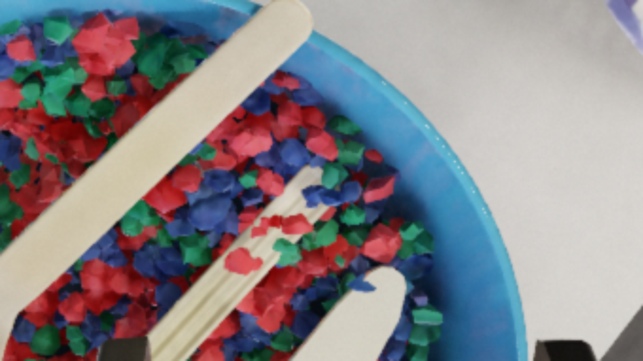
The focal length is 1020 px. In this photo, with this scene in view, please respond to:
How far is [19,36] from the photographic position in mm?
201

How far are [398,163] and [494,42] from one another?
2.41 inches

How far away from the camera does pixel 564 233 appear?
0.281 meters

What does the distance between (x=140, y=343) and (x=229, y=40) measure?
0.072 meters

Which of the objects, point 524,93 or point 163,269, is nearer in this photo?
point 163,269

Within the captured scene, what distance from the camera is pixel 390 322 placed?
0.224 m

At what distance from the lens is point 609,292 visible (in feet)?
0.944

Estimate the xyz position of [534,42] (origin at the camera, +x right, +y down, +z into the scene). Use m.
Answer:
(0.054, -0.035, 0.263)

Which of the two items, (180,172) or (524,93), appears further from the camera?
(524,93)

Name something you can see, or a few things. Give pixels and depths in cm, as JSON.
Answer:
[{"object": "beige fork", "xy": [173, 352], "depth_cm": 22.2}]

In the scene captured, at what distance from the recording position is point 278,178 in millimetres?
218

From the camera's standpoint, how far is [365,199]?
0.220m

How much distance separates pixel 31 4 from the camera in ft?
0.633

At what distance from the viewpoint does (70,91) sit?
8.47 inches

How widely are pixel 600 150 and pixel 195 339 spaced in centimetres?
12.1

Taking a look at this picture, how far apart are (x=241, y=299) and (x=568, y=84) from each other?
0.106 metres

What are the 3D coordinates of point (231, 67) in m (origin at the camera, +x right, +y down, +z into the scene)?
(-0.017, -0.021, 0.187)
